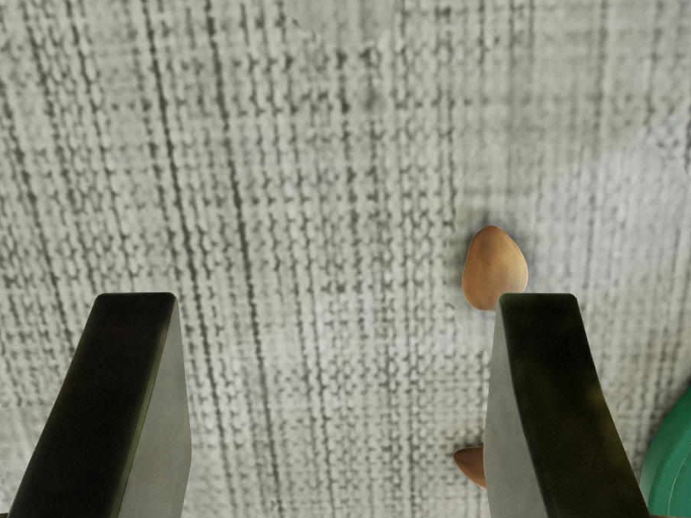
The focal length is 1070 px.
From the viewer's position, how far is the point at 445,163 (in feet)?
0.60

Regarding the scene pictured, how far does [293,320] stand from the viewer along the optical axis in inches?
7.89

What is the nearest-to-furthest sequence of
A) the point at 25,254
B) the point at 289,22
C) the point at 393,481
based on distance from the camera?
the point at 289,22, the point at 25,254, the point at 393,481

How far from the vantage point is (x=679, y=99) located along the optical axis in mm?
176

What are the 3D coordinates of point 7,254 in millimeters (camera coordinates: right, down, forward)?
(-61, -1, 192)

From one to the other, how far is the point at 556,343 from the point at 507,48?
91 millimetres

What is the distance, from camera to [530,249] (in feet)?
0.63

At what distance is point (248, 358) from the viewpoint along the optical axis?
0.673ft

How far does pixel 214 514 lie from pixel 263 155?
88mm

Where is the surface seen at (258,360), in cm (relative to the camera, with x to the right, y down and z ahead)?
(-1.7, 2.0, 20.6)

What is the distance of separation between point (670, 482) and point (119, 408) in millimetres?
156

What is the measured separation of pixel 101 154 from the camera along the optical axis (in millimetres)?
181

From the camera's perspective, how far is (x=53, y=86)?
0.571 ft

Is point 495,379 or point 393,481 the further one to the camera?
point 393,481

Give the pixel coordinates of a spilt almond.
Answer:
(497, 257)

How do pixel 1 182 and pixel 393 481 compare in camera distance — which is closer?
pixel 1 182

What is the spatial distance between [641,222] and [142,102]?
8.9cm

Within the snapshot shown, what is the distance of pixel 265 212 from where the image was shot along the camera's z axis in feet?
0.61
